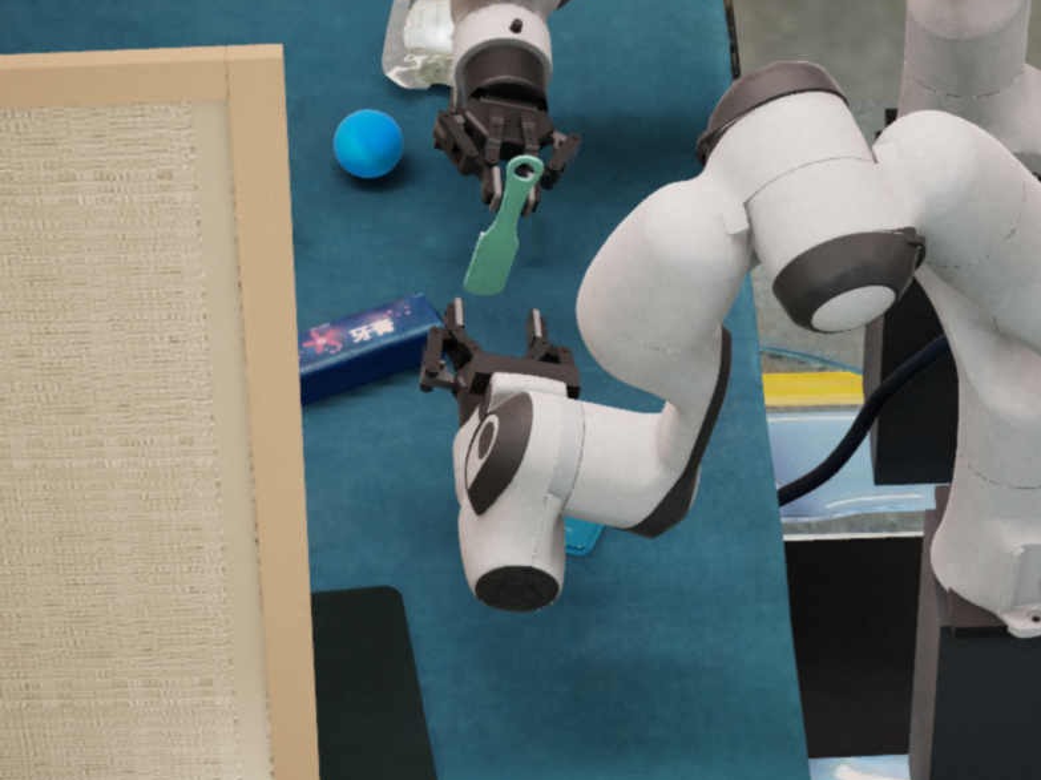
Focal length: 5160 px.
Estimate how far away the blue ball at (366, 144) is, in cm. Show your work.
Real size: about 6.4 cm
Opposite edges: (334, 144), (402, 144)
Size in pixels = 402 - 334 = 68 px
Depth = focal length * real size / size in pixels = 5160 * 6.4 / 68 = 485.6 cm
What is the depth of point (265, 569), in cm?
371.9
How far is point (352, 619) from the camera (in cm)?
439.1
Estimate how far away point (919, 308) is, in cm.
482.9
